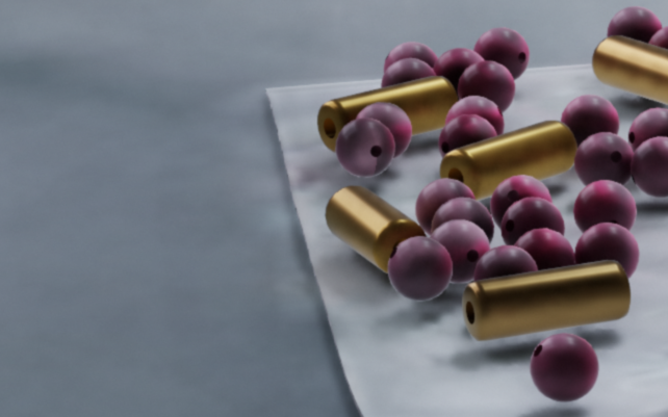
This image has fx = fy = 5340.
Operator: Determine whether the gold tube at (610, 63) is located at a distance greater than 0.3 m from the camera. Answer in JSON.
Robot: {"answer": true}
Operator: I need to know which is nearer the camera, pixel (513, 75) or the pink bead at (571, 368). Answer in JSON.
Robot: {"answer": "pink bead at (571, 368)"}
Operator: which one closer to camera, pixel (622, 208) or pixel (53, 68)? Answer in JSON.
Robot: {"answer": "pixel (622, 208)"}
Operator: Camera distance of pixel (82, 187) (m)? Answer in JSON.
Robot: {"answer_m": 0.719}
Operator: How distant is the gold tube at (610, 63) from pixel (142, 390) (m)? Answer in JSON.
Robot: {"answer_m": 0.128}
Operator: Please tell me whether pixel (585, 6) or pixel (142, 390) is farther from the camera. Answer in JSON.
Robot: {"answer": "pixel (585, 6)"}
